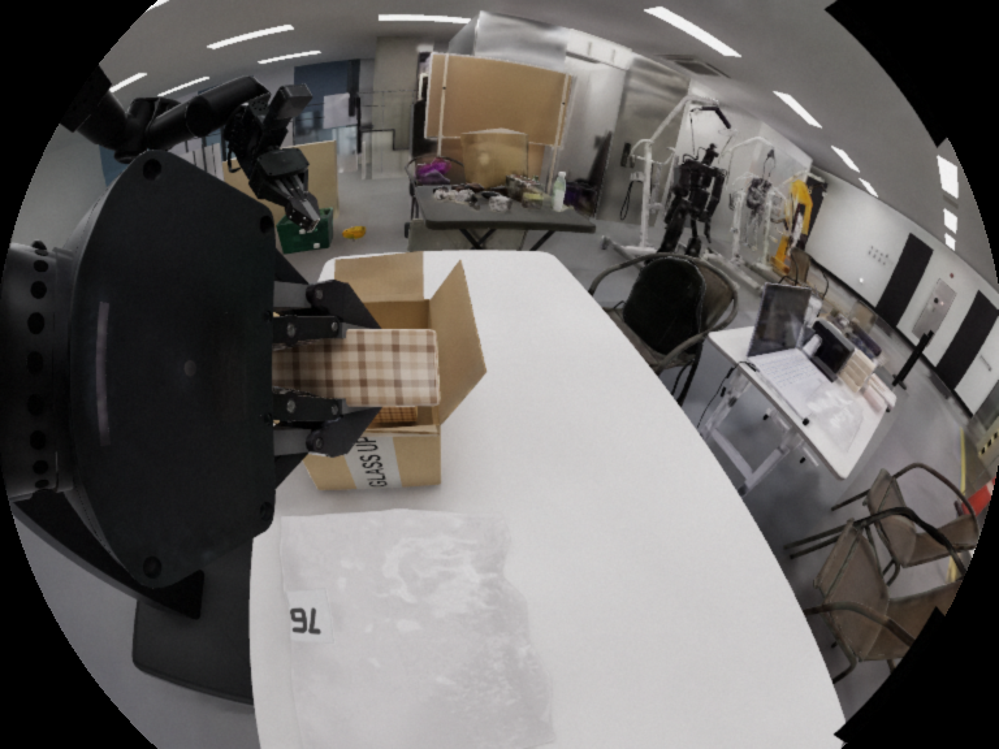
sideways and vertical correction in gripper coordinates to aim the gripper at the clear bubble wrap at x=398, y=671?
Left 0.9 inches and down 10.0 inches
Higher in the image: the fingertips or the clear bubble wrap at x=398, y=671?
The fingertips
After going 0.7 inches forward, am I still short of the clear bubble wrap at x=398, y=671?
Yes
